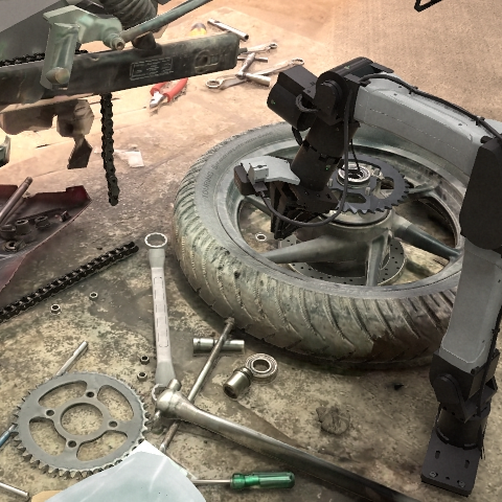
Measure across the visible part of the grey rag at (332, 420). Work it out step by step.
Actual size ≈ 4.5 cm
Edges: (318, 420), (350, 420)
Apparent size = 350 - 318 = 32 px
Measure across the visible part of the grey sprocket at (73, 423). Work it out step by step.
Actual size ≈ 19.2 cm
Edges: (16, 448), (140, 396)
Apparent size = sqrt((140 - 16)^2 + (448 - 396)^2) = 134 px
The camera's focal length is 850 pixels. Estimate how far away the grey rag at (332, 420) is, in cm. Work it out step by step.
Depth = focal length * actual size / apparent size = 850 * 4.5 / 32 = 119.5 cm
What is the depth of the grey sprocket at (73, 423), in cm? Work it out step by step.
Depth = focal length * actual size / apparent size = 850 * 19.2 / 134 = 121.8 cm
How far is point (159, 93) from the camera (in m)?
2.00
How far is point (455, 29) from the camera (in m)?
2.40
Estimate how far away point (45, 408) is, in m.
1.22
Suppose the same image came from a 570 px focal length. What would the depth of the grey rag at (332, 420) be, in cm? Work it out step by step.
Depth = focal length * actual size / apparent size = 570 * 4.5 / 32 = 80.2 cm
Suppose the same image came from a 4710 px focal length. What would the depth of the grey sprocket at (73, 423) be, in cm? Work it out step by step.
Depth = focal length * actual size / apparent size = 4710 * 19.2 / 134 = 674.9 cm
